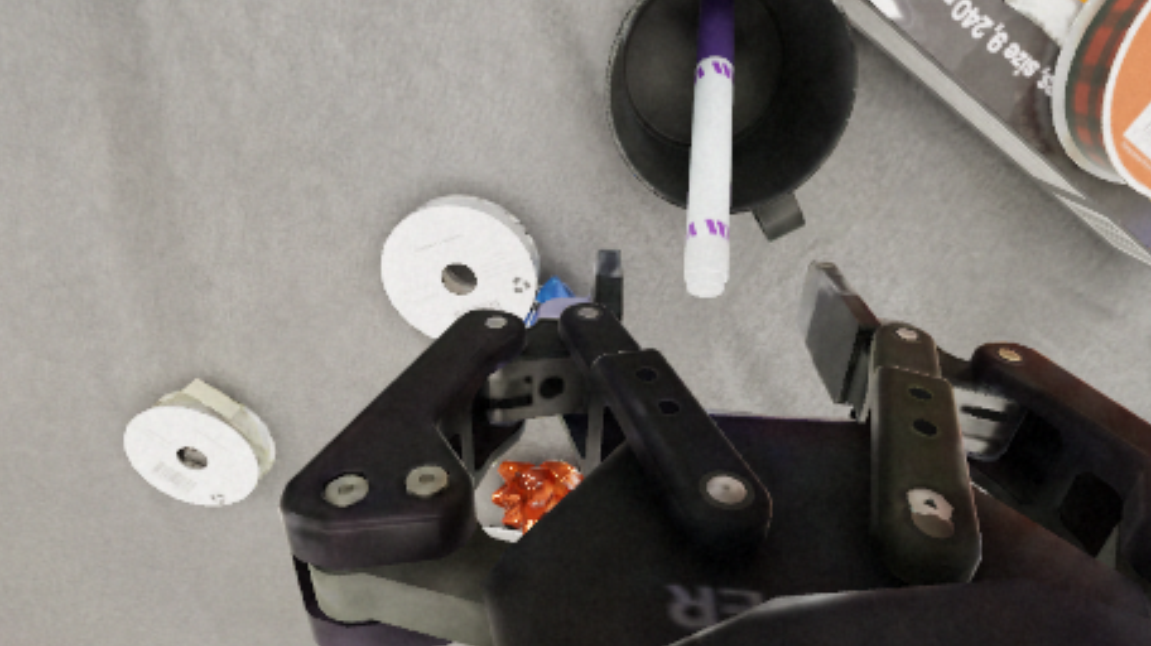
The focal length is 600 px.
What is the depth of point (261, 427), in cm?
39.8
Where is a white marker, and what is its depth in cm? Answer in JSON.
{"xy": [710, 79], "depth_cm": 22.0}
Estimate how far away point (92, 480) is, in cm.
42.6
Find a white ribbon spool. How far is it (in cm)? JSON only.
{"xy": [172, 442], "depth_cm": 38.0}
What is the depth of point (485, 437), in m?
0.122
